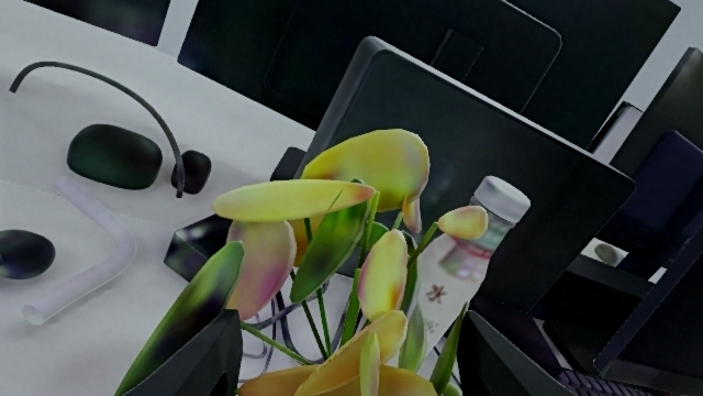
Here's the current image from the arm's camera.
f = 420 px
Query: From the wrist camera view, how far is the black rounded bulb at (x=26, y=263) from the fingertips? Round it.
Result: Distance is 28 centimetres.
